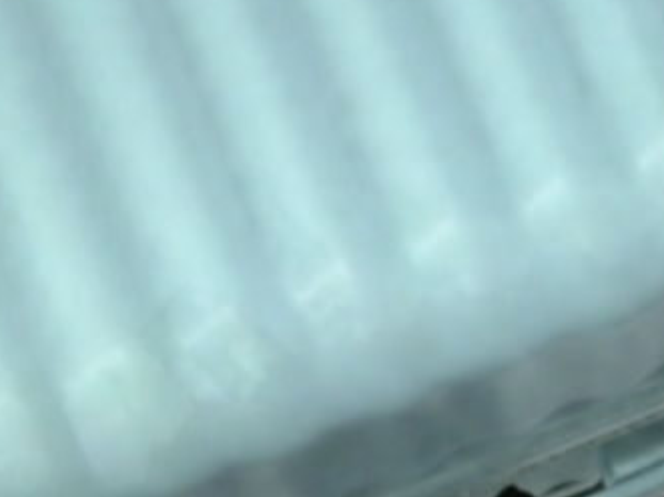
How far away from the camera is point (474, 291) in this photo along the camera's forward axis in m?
0.790

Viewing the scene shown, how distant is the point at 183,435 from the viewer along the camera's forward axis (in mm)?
788

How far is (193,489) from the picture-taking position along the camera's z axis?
0.798 metres

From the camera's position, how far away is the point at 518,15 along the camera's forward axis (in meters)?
0.803

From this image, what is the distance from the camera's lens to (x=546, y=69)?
0.799 meters

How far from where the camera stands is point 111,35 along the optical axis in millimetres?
806

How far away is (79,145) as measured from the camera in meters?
0.801

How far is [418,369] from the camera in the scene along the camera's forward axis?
794 millimetres

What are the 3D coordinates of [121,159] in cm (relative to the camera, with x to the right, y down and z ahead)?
(-5.3, -2.3, 80.1)

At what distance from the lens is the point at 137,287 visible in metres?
0.792
